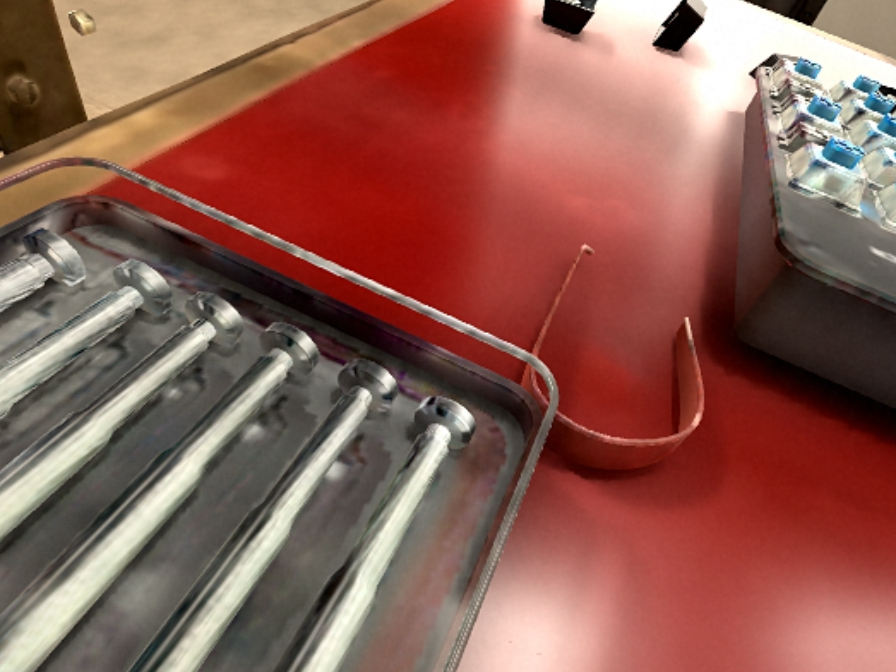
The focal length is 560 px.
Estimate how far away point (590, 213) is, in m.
0.125
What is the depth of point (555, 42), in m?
0.192
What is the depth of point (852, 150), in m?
0.107
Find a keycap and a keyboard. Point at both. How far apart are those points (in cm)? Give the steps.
Keycap: at (573, 16), depth ≈ 19.5 cm
Keyboard: at (843, 270), depth ≈ 8.9 cm
Difference in the image plane ≈ 10.1 cm
Depth difference = 19.5 - 8.9 = 10.6 cm
Distance = √(difference in the image plane² + depth difference²) = √(10.1² + 10.6²) = 14.6 cm
